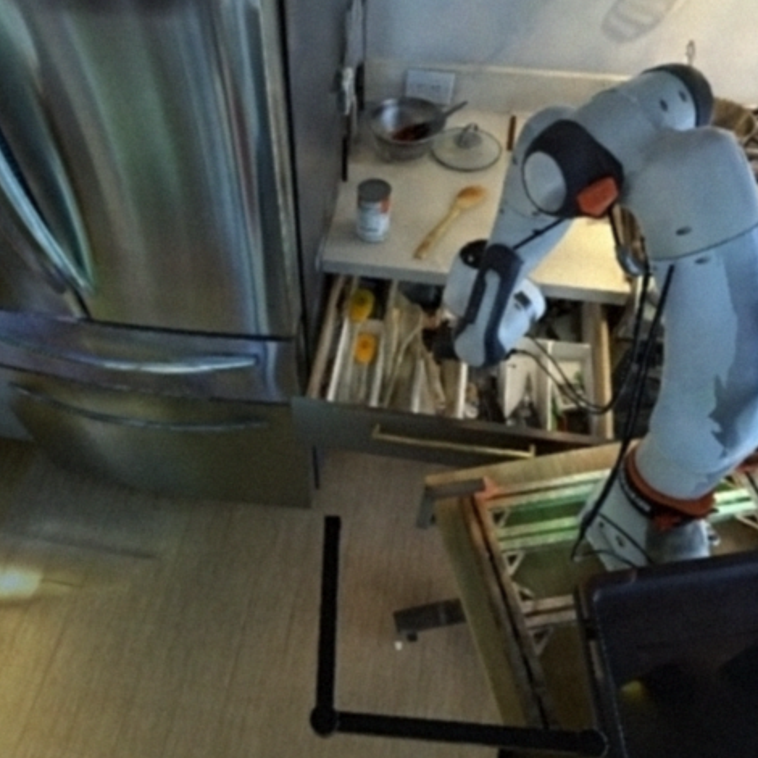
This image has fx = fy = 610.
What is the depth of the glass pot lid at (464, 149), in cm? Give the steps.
True size ~ 16.9 cm
Edges: (435, 158), (496, 140)
Size in the image = sqrt((496 - 435)**2 + (158 - 140)**2) = 64 px
Depth = focal length * true size / size in the image = 610 * 16.9 / 64 = 161.1 cm
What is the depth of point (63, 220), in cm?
111.4
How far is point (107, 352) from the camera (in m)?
1.434
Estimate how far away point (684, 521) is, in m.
0.860
